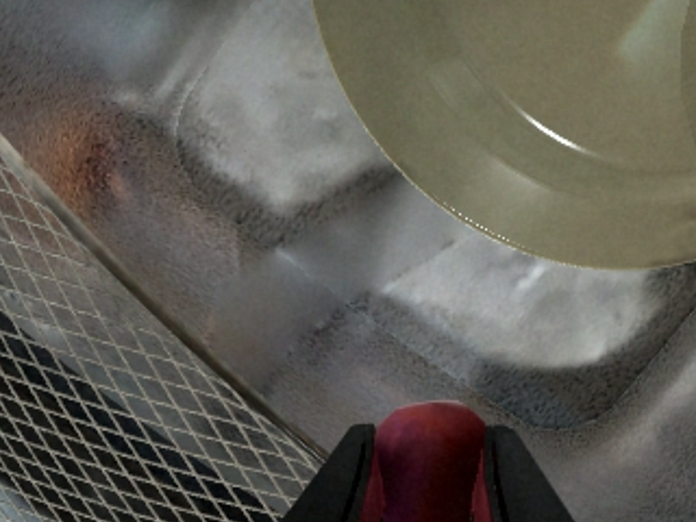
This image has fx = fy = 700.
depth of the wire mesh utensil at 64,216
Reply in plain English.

Roughly 11.6 cm.

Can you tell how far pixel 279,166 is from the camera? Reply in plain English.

Roughly 25.0 cm.

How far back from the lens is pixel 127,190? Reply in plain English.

24.8 cm, roughly.

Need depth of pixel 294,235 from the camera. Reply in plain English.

About 25.6 cm.

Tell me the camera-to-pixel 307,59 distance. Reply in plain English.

I'd estimate 23.9 cm.

